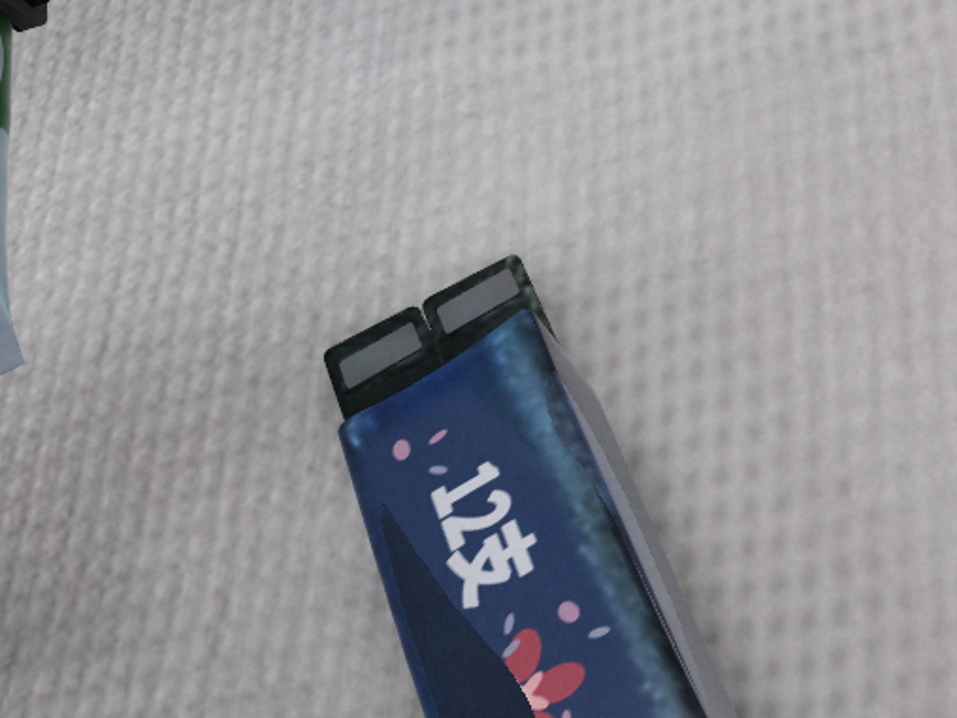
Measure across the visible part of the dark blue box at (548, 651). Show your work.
True span ≈ 6.7 cm
Opposite edges: (422, 706), (683, 594)
Span in the image = sqrt((683 - 422)^2 + (706 - 594)^2) = 284 px
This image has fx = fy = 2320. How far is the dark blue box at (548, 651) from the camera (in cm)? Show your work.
Distance from the camera = focal length * true span / span in the image = 2320 * 6.7 / 284 = 54.7 cm
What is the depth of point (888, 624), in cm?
55.0
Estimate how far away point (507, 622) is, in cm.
52.1
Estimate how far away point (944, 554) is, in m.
0.554
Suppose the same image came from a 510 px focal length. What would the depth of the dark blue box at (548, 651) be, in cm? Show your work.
Distance from the camera = focal length * true span / span in the image = 510 * 6.7 / 284 = 12.0 cm
